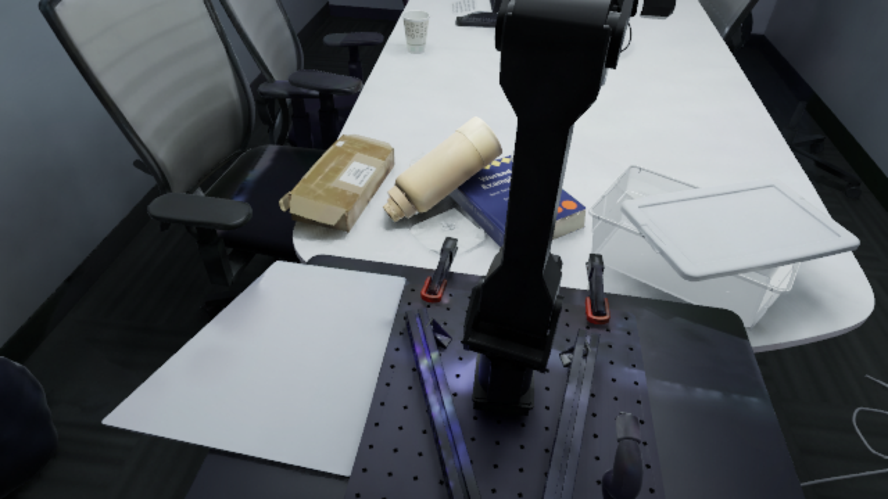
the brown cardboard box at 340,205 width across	146 mm
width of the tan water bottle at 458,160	88 mm
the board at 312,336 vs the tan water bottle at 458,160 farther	The tan water bottle
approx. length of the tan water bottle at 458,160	212 mm
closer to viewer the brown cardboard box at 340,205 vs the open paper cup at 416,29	The brown cardboard box
